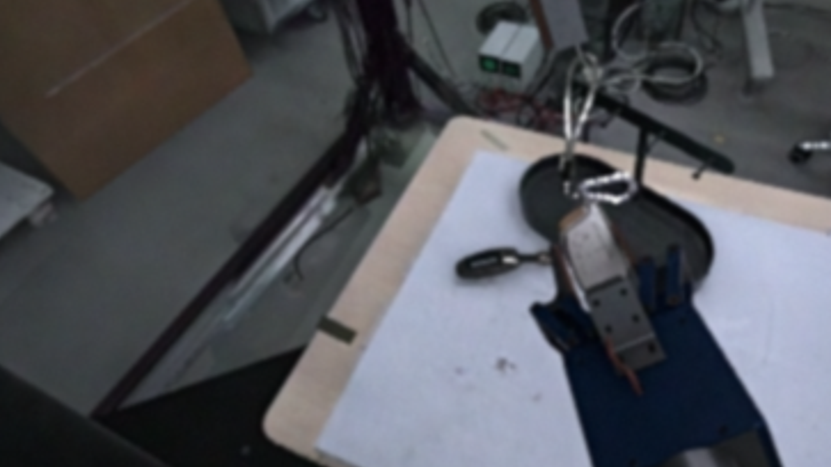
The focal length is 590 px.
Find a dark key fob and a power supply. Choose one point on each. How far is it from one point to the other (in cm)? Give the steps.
Dark key fob: at (491, 257), depth: about 82.3 cm
Power supply: at (493, 51), depth: about 193.6 cm
Offset across the image: about 49.4 cm
Depth offset = 193.6 - 82.3 = 111.3 cm
Distance = sqrt(offset across the image^2 + depth offset^2) = sqrt(49.4^2 + 111.3^2) = 121.8 cm
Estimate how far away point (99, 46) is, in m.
1.729
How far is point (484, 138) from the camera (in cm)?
103.3
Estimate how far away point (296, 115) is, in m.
2.056
